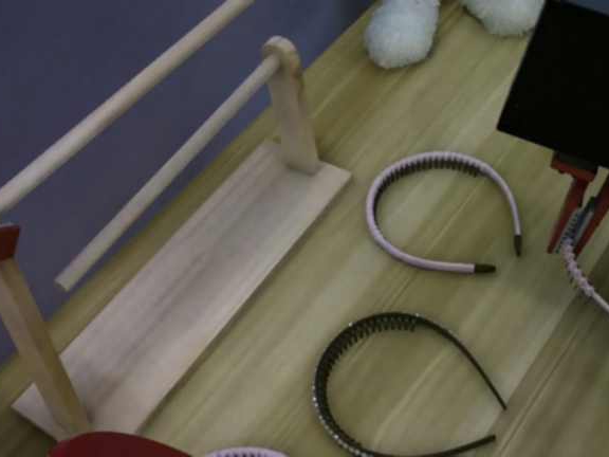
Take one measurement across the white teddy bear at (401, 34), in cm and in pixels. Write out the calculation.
Actual size ≈ 7.3 cm
Endpoints: (363, 34), (434, 34)
Apparent size = 434 − 363 = 71 px
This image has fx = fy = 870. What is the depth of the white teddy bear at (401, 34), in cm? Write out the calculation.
Depth = focal length × actual size ÷ apparent size = 870 × 7.3 ÷ 71 = 89.5 cm
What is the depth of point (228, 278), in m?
0.733
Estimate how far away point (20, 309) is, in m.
0.524
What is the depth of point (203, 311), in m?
0.714
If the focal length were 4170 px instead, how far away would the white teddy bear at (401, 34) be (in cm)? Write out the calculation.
Depth = focal length × actual size ÷ apparent size = 4170 × 7.3 ÷ 71 = 428.7 cm
